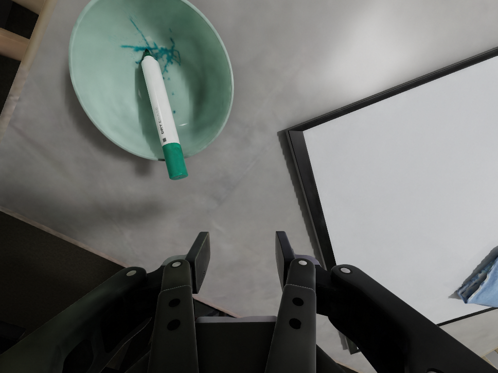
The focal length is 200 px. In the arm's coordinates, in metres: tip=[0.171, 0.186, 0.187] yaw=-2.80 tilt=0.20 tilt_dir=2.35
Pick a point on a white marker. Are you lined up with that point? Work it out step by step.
White marker: at (171, 135)
Going straight down, the gripper lands at: (236, 172)
Gap right in the image ≈ -0.068 m
Gap up in the image ≈ 0.066 m
Image right, in the arm's axes = (cos(yaw), sin(yaw)) = (cos(-2.80), sin(-2.80)) = (-0.942, -0.335)
Image up, in the arm's axes = (-sin(yaw), cos(yaw)) = (0.335, -0.942)
Move = gap right · image right + gap up · image up = -0.068 · (-0.942, -0.335) + 0.066 · (0.335, -0.942) = (0.086, -0.039) m
Goal = tip + move = (0.171, 0.186) + (0.086, -0.039) = (0.257, 0.147) m
Length of the move = √(0.086² + (-0.039)²) = 0.094 m
Lined up (within 0.02 m)? 0.094 ≥ 0.02, so no
